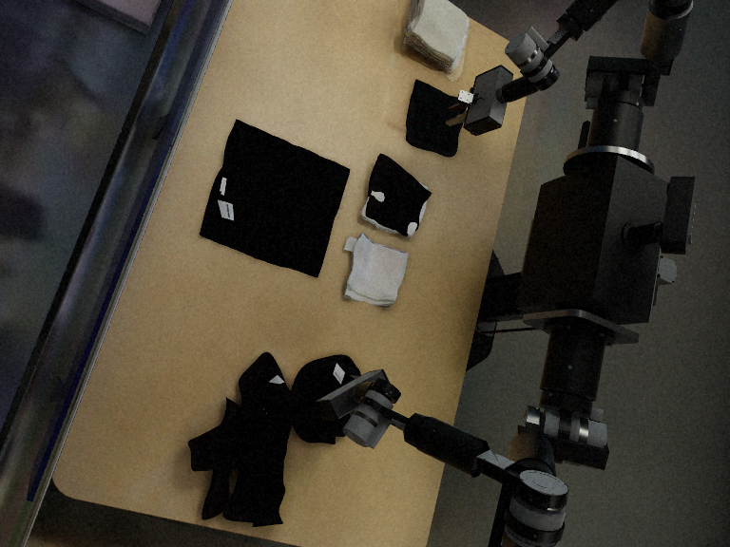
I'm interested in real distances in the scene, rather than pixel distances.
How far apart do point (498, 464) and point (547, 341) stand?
187.7cm

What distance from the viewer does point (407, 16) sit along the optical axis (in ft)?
5.92

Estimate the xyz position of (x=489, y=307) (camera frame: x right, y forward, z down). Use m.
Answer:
(0.417, 2.147, 0.113)

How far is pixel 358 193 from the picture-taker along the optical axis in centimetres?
167.0

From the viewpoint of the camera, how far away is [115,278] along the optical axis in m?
1.03

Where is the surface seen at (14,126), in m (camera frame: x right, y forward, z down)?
(-0.713, 1.309, -0.299)

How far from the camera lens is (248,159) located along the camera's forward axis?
61.10 inches

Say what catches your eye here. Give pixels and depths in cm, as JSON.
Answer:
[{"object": "folded white towel", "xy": [433, 29], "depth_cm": 174.5}, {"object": "crumpled black towel", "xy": [206, 455], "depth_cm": 135.9}]

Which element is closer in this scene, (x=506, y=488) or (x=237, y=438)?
(x=506, y=488)

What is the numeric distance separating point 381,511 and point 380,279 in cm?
57.5

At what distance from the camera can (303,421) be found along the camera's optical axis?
1.50m

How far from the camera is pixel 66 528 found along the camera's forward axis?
1.54m

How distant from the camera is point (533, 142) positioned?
291.1 centimetres

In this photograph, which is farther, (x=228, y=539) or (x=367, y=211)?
(x=228, y=539)

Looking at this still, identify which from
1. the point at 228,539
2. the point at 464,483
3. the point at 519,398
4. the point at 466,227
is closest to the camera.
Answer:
the point at 466,227

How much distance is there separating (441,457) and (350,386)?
31.8 cm

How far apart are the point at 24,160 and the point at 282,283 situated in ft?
1.99

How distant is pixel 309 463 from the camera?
1.52 m
